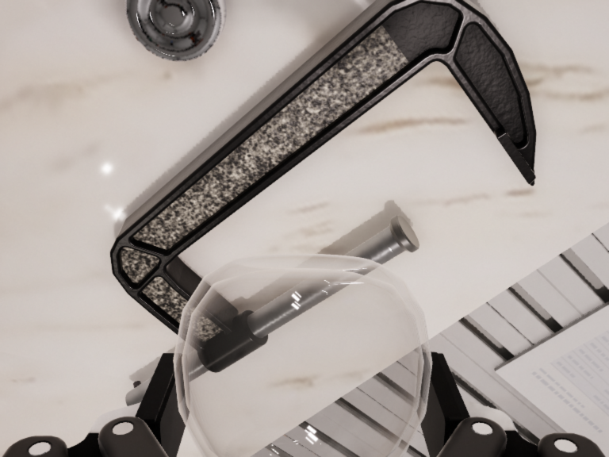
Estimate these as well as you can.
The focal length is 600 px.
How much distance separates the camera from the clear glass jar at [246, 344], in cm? 14.9 centimeters.
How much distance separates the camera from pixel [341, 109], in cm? 33.8 centimeters.
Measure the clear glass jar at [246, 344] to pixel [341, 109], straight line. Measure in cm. 21.4 centimeters.
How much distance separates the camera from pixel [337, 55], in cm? 31.6 centimeters.
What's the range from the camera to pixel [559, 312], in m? 0.460 meters.
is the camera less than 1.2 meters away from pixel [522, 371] Yes.
